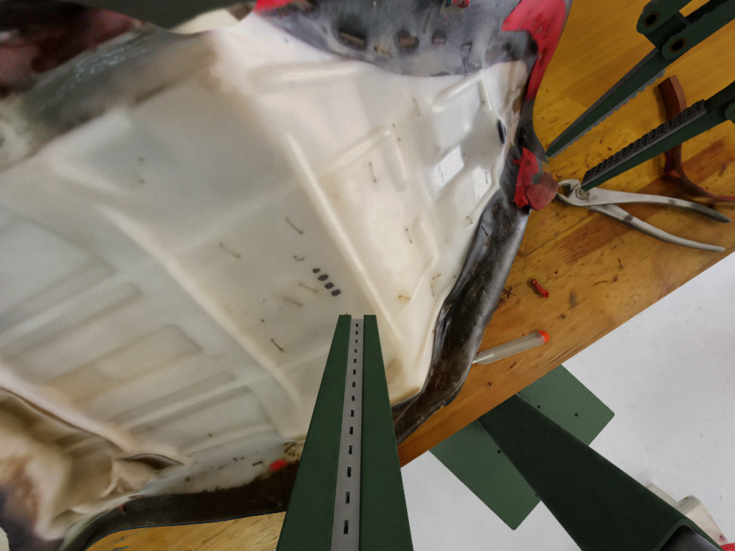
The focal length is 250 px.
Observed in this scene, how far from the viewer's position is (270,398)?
0.14 metres

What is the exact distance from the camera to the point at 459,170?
0.573 ft

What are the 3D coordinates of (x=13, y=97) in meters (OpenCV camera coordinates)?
(-0.094, -0.048, 0.067)

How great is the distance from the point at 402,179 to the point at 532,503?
124.5cm

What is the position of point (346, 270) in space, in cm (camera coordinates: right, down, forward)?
(-0.9, -0.2, 11.0)

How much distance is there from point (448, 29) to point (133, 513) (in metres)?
0.39

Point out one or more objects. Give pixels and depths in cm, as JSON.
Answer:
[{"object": "orange-tipped tube", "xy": [532, 341], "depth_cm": 25.6}, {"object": "silver pliers", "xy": [596, 194], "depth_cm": 26.6}, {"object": "flat pink scrap", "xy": [542, 190], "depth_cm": 22.3}, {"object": "brown strap", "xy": [667, 171], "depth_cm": 26.9}]

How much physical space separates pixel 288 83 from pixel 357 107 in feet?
0.13

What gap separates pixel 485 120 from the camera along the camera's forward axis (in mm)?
174

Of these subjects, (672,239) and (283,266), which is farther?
(672,239)

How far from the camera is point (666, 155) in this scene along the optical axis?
0.889ft

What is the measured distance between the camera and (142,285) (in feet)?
0.36

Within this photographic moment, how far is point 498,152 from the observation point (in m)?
0.19

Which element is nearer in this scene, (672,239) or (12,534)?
(12,534)

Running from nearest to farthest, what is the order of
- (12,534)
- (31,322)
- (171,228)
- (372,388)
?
(372,388) → (171,228) → (31,322) → (12,534)

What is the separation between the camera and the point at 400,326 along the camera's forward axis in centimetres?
13.0

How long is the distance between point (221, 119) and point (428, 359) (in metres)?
0.15

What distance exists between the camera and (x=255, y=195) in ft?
0.31
